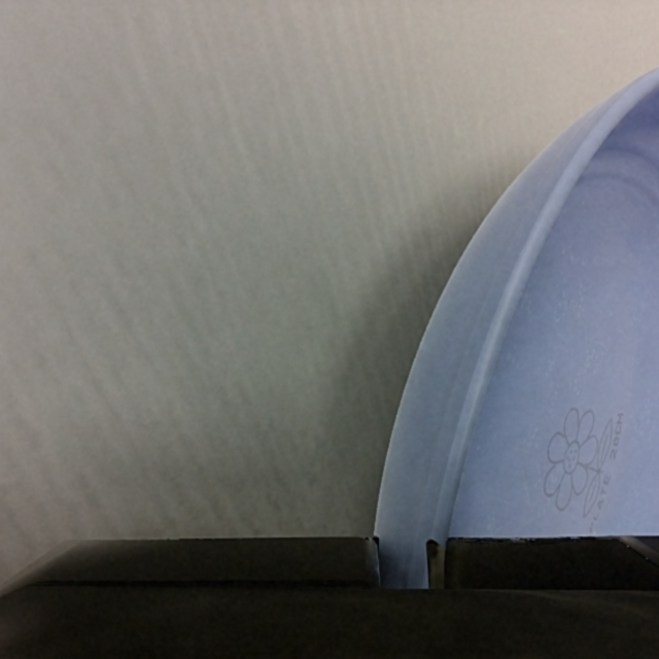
### Depth estimate for the surface at column 607, row 463, please.
(A) 3.5 in
(B) 6.0 in
B

### Tell me the distance from the viewpoint to the surface at column 578, row 125.
(A) 1.9 in
(B) 3.2 in
B

### Is the surface at column 234, row 257 more remote from the camera than the surface at column 227, row 630?
(A) No
(B) Yes
B

